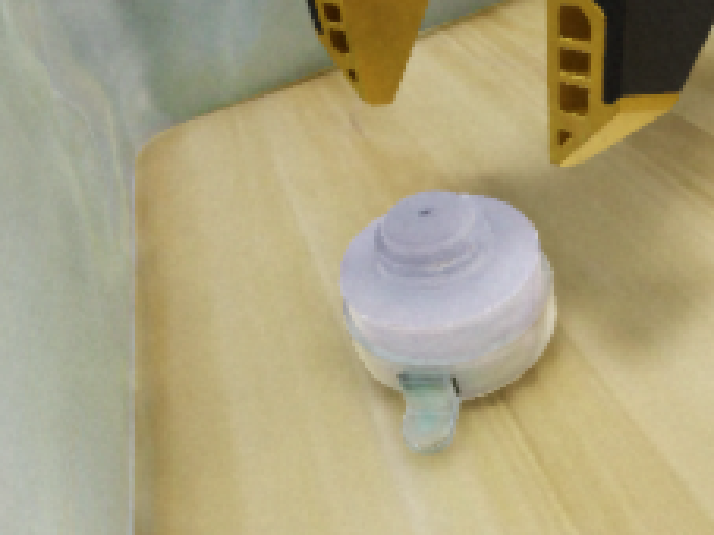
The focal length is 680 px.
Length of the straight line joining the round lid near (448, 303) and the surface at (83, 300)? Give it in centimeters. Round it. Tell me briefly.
Around 15 cm.
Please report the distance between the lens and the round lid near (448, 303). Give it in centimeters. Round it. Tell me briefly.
Roughly 25 cm.
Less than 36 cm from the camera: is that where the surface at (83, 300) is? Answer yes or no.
yes
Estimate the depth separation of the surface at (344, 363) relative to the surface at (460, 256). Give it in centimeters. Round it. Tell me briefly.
The surface at (344, 363) is 6 cm farther back.
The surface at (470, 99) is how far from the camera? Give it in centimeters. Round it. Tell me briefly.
Looks like 45 cm.
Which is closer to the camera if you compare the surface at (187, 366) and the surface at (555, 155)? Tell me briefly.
That's the surface at (555, 155).
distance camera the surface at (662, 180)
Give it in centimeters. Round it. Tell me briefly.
Close to 34 cm.
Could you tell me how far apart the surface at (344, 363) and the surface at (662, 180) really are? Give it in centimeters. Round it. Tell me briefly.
Roughly 18 cm in a straight line.
